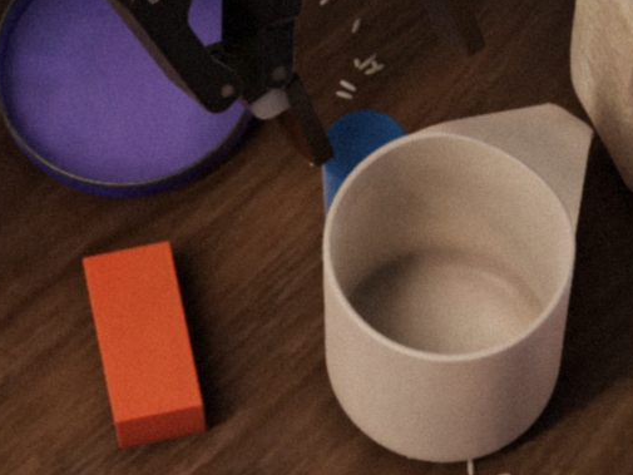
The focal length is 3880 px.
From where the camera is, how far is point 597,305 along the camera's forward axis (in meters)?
1.325

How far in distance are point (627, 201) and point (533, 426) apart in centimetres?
8.9

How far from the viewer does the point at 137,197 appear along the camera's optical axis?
134.1cm

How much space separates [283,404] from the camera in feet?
4.314

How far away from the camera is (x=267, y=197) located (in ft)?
4.405

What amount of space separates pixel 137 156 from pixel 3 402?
0.327 feet

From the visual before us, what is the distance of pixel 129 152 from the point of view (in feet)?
4.419

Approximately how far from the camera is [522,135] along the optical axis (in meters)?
1.253

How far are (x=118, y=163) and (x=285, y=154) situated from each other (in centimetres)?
5.8

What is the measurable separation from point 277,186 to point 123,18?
15.8 centimetres

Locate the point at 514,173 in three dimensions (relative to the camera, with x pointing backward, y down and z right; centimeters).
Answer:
(-124.9, -2.1, 6.4)

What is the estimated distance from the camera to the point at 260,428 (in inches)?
51.65

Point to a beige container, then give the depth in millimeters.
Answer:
(436,219), 1301 millimeters

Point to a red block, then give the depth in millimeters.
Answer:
(152, 399), 1287 millimeters

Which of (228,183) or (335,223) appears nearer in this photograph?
(335,223)

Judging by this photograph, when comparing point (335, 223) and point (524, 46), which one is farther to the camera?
point (524, 46)

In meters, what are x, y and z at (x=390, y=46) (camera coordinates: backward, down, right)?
(-1.362, -0.067, 0.026)

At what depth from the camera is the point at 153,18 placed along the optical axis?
1.182 meters
